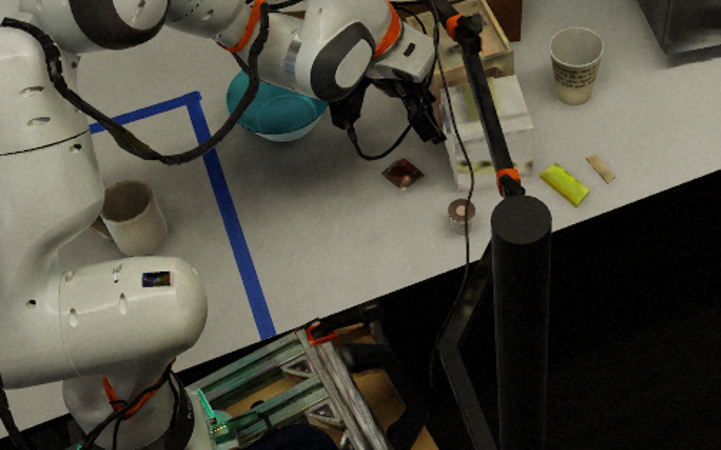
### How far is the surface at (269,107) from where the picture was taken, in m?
Looks like 1.86 m.

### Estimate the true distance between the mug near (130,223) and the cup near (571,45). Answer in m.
Roughly 0.76 m.

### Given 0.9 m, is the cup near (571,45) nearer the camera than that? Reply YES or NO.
NO

